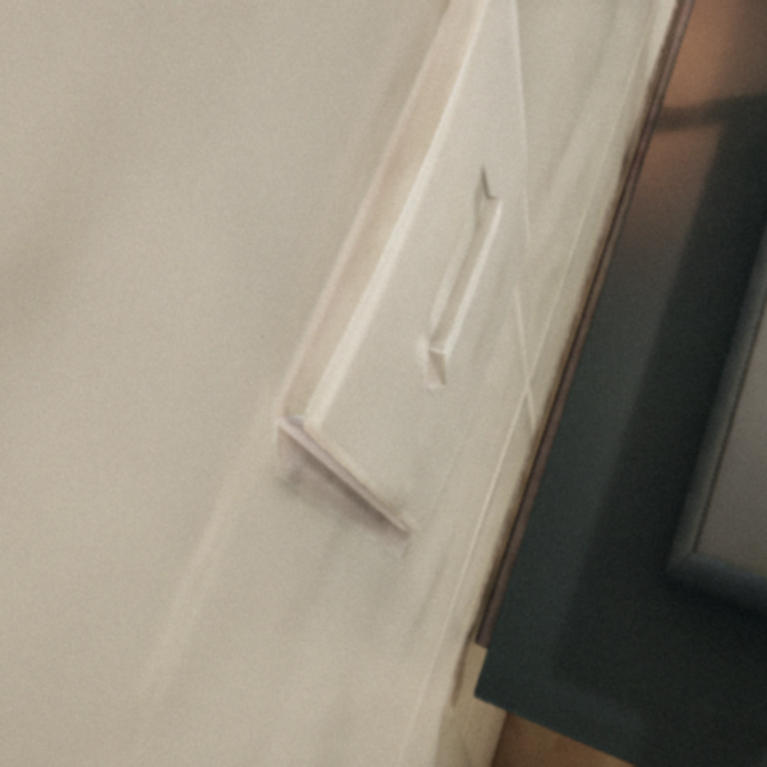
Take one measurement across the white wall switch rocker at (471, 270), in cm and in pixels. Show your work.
True size ≈ 4.6 cm
Endpoints: (435, 369), (499, 198)
Size in the image = √((499 − 435)² + (369 − 198)²) = 183 px
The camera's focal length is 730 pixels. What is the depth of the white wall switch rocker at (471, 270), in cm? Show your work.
Distance = focal length × true size ÷ size in the image = 730 × 4.6 ÷ 183 = 18.3 cm
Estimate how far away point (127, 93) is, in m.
0.077
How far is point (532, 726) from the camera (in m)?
1.070
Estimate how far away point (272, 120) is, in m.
0.103
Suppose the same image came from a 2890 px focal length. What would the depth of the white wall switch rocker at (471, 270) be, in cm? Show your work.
Distance = focal length × true size ÷ size in the image = 2890 × 4.6 ÷ 183 = 72.6 cm
